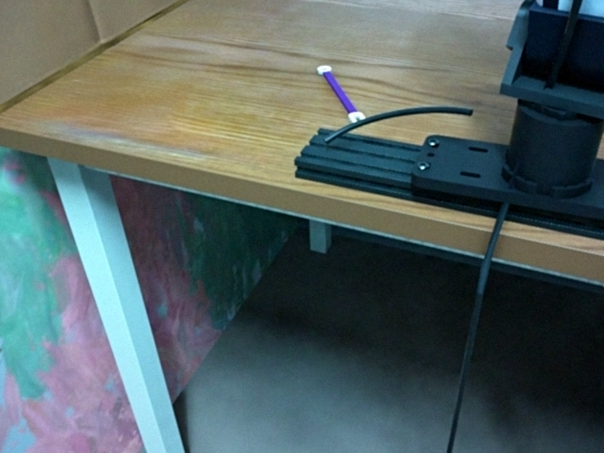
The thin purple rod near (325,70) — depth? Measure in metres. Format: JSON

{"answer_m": 0.717}

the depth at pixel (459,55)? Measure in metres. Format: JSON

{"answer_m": 0.747}

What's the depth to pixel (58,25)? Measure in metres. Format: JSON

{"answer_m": 0.733}

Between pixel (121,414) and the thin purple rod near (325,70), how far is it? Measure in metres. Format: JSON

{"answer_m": 0.740}

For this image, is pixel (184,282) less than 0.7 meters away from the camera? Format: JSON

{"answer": false}

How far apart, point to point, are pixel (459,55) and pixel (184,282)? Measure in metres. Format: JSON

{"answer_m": 0.710}

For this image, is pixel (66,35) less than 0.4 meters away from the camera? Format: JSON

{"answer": false}

